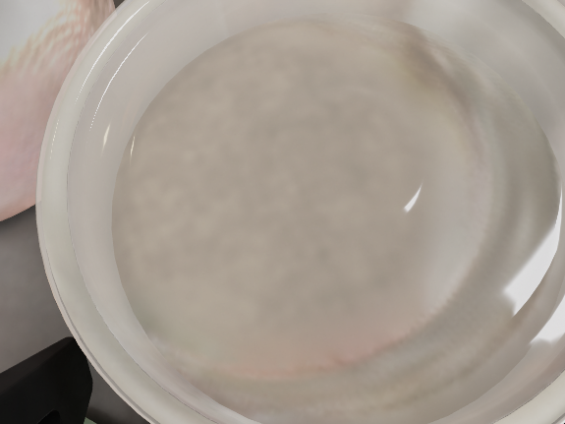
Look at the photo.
sideways offset of pixel x=138, y=417 from fingertips: 4.8 cm to the left.
TCP centering move for pixel x=30, y=127: 7.4 cm to the left, then 3.5 cm up.
tool tip to pixel x=21, y=264: 10.1 cm.
